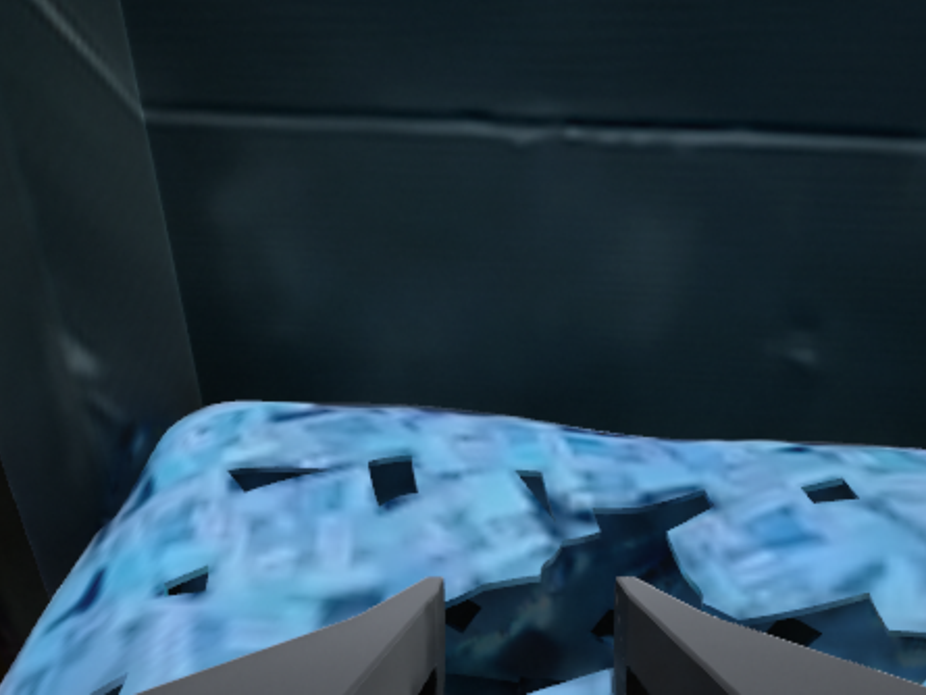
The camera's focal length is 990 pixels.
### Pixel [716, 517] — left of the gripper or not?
No

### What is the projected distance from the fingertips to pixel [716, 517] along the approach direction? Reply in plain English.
The forward offset of pixel [716, 517] from the gripper's fingertips along the tool axis is 4.6 cm.

